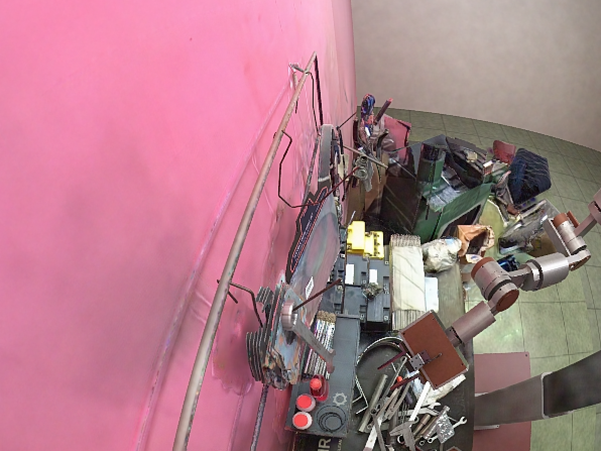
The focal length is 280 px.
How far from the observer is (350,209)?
2199 millimetres

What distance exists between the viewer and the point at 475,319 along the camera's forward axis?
1.474 feet

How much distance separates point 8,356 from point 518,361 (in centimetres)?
164.9

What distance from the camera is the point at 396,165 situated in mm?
1625

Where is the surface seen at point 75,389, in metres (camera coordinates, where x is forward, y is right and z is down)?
(0.106, -0.130, 0.093)

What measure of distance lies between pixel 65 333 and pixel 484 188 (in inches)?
73.58

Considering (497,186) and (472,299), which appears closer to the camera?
(497,186)

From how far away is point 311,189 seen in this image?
2.426 feet

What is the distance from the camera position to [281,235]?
1.656ft

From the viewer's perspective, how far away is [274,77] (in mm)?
407

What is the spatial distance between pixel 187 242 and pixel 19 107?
6.73 inches

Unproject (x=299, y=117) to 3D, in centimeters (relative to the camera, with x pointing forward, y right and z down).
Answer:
(57.9, -0.2, -23.1)

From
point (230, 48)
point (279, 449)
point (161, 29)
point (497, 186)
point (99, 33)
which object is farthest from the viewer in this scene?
point (497, 186)

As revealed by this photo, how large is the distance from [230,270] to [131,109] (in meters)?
0.139

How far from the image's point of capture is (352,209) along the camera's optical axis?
219.6 cm

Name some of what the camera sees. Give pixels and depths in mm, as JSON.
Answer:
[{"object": "dark battery", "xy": [379, 272], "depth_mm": 851}, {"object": "yellow battery", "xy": [354, 245], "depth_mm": 893}]

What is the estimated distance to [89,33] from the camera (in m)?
0.102

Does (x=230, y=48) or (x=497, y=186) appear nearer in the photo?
(x=230, y=48)
